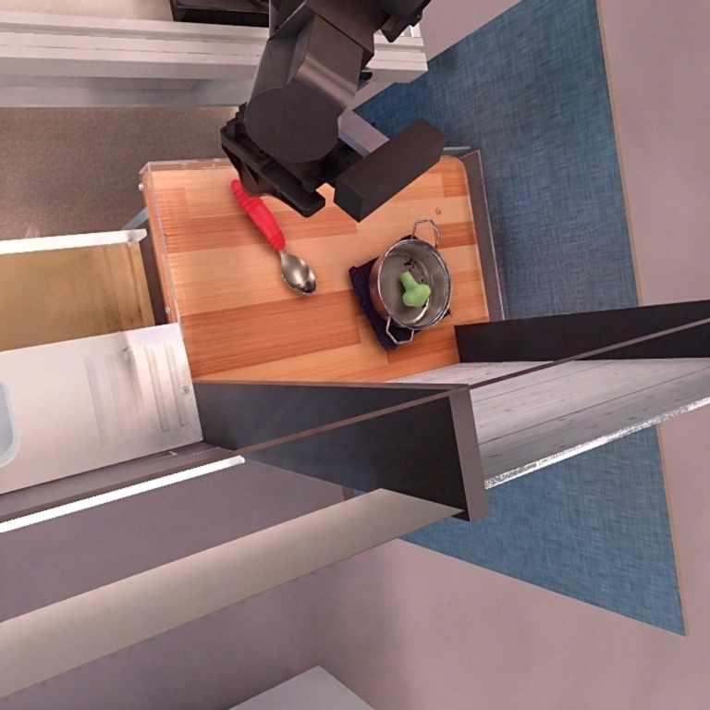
<question>Give the depth of the purple cloth at pixel (x=361, y=275) relative to the camera.
[A] 116 cm
[B] 71 cm
[C] 44 cm
[D] 187 cm</question>
<answer>B</answer>
<question>I want to know how far the silver metal pot at pixel (x=396, y=309) is from the camera.
[A] 45 cm
[B] 119 cm
[C] 73 cm
[D] 193 cm</question>
<answer>C</answer>
<question>Distance from camera: which is greater, the spoon at pixel (x=305, y=275) or the point at (x=410, y=177)?
[A] the point at (x=410, y=177)
[B] the spoon at pixel (x=305, y=275)</question>
<answer>B</answer>
<question>Compute the depth of the point at (x=161, y=457) in camera coordinates.
[A] 85 cm
[B] 125 cm
[C] 39 cm
[D] 57 cm</question>
<answer>D</answer>
<question>camera to the point at (x=365, y=641) distance pls
[A] 80 cm
[B] 132 cm</question>
<answer>B</answer>
<question>Checking: how far is the point at (x=42, y=205) from my camera right now?
[A] 182 cm
[B] 103 cm
[C] 320 cm</question>
<answer>B</answer>
